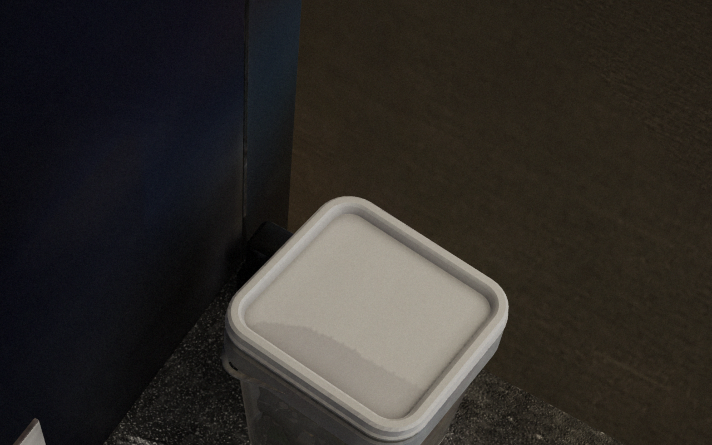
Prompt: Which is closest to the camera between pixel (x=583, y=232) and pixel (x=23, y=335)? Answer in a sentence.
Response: Checking pixel (x=583, y=232) against pixel (x=23, y=335), the one with less depth is pixel (x=23, y=335).

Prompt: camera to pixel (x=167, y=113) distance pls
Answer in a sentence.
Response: From where the picture was taken, pixel (x=167, y=113) is about 1.06 m away.

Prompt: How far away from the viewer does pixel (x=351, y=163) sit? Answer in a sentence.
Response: The z-distance from the camera to pixel (x=351, y=163) is 2.60 m.

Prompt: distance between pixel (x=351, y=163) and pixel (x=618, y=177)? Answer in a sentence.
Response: Pixel (x=351, y=163) and pixel (x=618, y=177) sit about 0.55 m from each other.

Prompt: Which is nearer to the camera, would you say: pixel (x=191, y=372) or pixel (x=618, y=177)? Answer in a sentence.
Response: In the depth comparison of pixel (x=191, y=372) and pixel (x=618, y=177), the closer one is pixel (x=191, y=372).

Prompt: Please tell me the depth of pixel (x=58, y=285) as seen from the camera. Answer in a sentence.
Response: The distance between the camera and pixel (x=58, y=285) comes out to 1.02 m.

